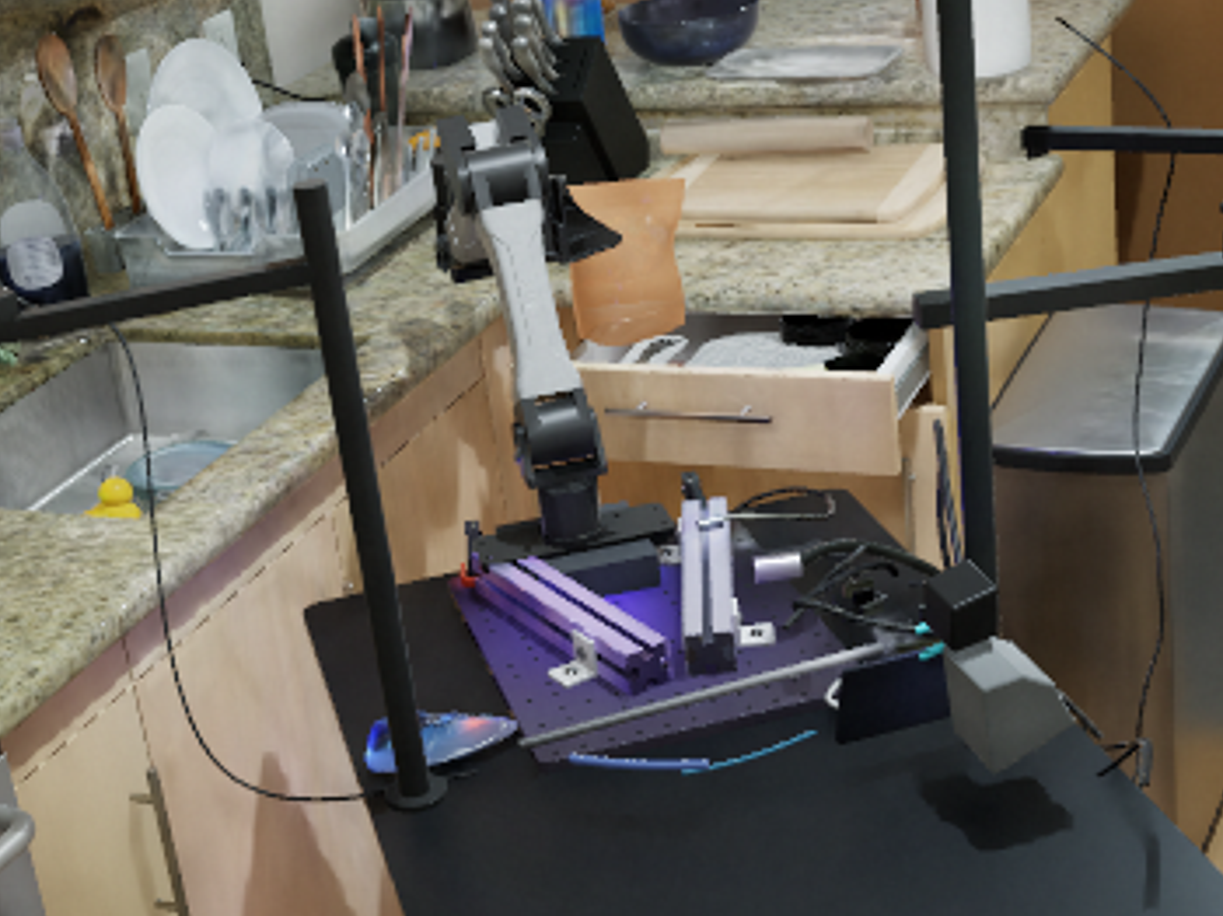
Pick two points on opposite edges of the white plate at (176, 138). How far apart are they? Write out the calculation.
Actual size ≈ 18.9 cm
Edges: (174, 105), (179, 244)
Size in pixels = sqrt((179 - 174)^2 + (244 - 105)^2) = 139 px
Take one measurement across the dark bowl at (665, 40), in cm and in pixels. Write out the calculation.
Actual size ≈ 19.3 cm
Edges: (618, 29), (754, 29)
Size in pixels = 754 - 618 = 136 px
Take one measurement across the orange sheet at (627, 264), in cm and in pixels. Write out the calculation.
Actual size ≈ 19.1 cm
Edges: (627, 182), (627, 346)
Size in pixels = 346 - 182 = 164 px
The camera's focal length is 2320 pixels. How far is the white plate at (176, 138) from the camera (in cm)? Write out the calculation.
Distance = focal length * actual size / size in pixels = 2320 * 18.9 / 139 = 315.5 cm
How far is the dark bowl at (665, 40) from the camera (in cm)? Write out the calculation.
Distance = focal length * actual size / size in pixels = 2320 * 19.3 / 136 = 329.2 cm
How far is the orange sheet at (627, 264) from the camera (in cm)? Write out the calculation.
Distance = focal length * actual size / size in pixels = 2320 * 19.1 / 164 = 270.2 cm
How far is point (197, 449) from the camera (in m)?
2.828
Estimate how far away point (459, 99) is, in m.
3.391
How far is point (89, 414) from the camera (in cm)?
295.8
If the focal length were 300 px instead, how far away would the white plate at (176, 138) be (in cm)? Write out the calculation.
Distance = focal length * actual size / size in pixels = 300 * 18.9 / 139 = 40.8 cm
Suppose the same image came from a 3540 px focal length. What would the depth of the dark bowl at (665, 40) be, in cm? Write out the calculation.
Distance = focal length * actual size / size in pixels = 3540 * 19.3 / 136 = 502.4 cm
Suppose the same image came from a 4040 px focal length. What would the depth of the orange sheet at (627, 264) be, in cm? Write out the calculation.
Distance = focal length * actual size / size in pixels = 4040 * 19.1 / 164 = 470.5 cm
